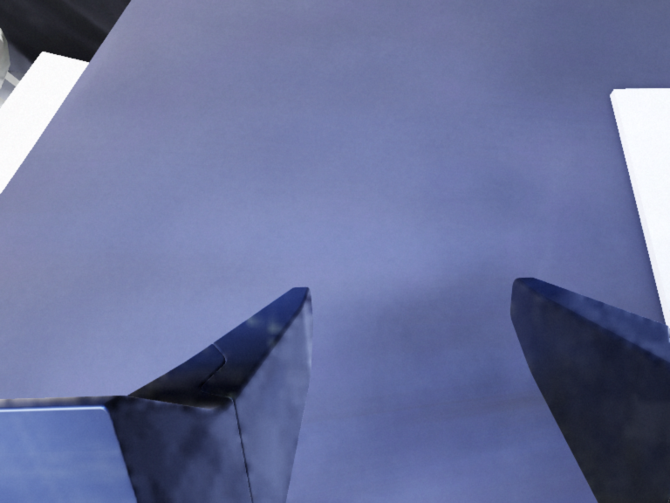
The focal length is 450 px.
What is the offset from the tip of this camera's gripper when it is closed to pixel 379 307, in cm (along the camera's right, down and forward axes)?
(1.1, 2.5, 19.1)

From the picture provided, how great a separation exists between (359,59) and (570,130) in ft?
0.582

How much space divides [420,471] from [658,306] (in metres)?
0.183

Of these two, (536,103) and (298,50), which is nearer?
(536,103)

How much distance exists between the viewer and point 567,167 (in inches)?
13.00

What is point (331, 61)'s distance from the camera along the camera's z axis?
38.4 cm

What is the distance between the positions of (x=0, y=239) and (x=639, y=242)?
0.456 metres

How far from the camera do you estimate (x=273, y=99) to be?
0.372 meters

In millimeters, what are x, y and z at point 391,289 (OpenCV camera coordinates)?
(38, 25, 303)

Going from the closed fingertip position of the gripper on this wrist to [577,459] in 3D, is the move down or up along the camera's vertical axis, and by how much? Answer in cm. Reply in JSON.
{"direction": "down", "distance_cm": 2.5}

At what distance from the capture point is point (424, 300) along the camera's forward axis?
299mm

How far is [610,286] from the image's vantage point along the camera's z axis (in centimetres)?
29.4

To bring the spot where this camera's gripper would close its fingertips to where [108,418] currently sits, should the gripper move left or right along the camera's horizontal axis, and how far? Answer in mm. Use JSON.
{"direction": "left", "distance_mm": 35}

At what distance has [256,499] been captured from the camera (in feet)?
0.213

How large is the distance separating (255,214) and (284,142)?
65mm

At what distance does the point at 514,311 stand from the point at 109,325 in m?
0.283

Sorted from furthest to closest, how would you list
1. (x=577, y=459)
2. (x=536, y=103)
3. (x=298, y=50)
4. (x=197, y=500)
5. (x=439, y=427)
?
(x=298, y=50)
(x=536, y=103)
(x=439, y=427)
(x=577, y=459)
(x=197, y=500)

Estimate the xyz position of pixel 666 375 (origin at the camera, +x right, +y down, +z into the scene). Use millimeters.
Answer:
(43, 16, 59)

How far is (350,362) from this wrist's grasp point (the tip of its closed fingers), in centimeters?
18.8

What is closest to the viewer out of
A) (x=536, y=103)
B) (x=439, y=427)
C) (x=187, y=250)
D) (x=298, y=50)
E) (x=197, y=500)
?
(x=197, y=500)

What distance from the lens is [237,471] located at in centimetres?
5.8

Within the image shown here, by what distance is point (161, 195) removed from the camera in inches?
13.53

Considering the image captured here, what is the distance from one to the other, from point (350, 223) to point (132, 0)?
0.317 metres

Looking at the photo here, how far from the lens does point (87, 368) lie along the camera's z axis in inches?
11.64

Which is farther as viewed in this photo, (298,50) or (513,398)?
(298,50)

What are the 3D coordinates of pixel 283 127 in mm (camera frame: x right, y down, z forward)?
(-41, -98, 361)

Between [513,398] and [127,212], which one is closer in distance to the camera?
[513,398]
